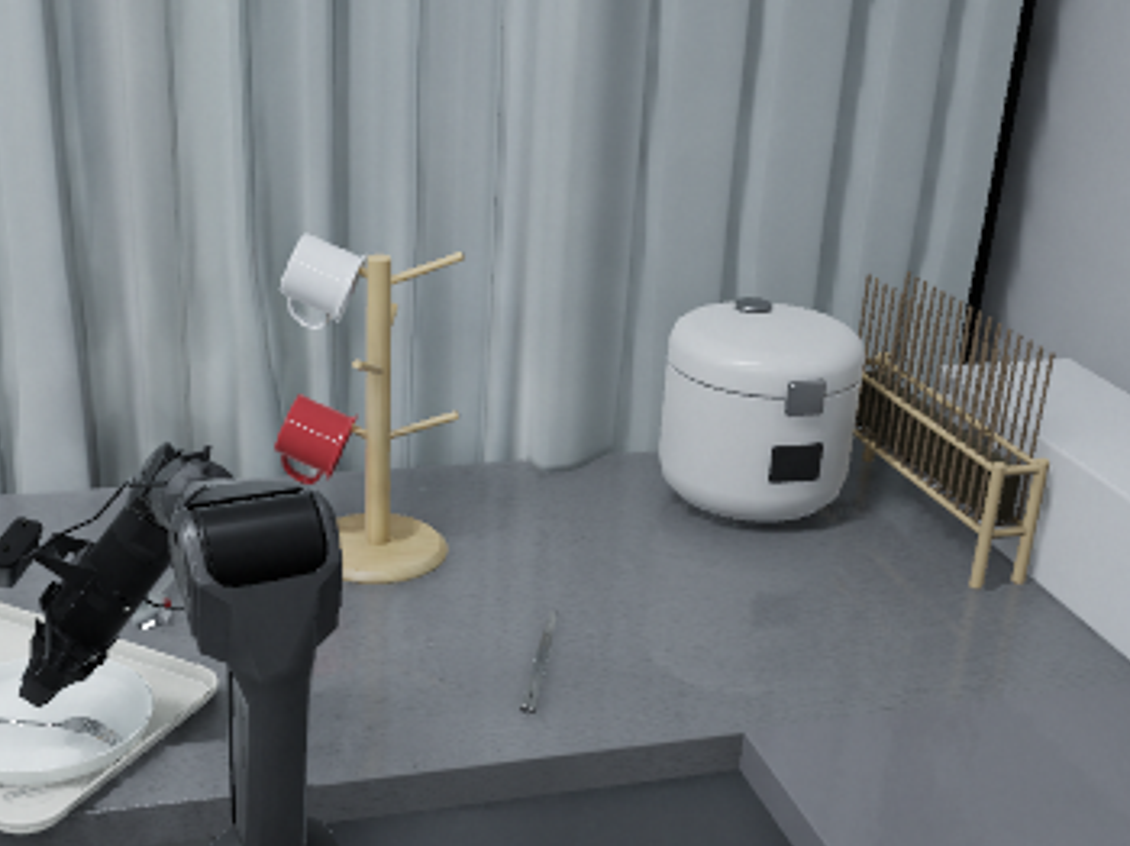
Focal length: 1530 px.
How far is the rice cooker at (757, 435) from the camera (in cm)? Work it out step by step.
True size ≈ 25.3 cm
Endpoints: (749, 519), (771, 302)
Size in pixels = √((771 − 749)² + (519 − 302)²) = 218 px
Depth = focal length × true size ÷ size in pixels = 1530 × 25.3 ÷ 218 = 177.6 cm
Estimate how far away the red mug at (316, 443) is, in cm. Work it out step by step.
True size ≈ 6.7 cm
Endpoints: (281, 428), (341, 454)
Size in pixels = √((341 − 281)² + (454 − 428)²) = 65 px
Depth = focal length × true size ÷ size in pixels = 1530 × 6.7 ÷ 65 = 157.7 cm
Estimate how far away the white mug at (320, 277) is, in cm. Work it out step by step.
True size ≈ 9.2 cm
Endpoints: (301, 326), (333, 245)
Size in pixels = √((333 − 301)² + (326 − 245)²) = 87 px
Depth = focal length × true size ÷ size in pixels = 1530 × 9.2 ÷ 87 = 161.8 cm
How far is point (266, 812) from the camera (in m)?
1.00
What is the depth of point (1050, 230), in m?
1.94
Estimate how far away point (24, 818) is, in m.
1.20
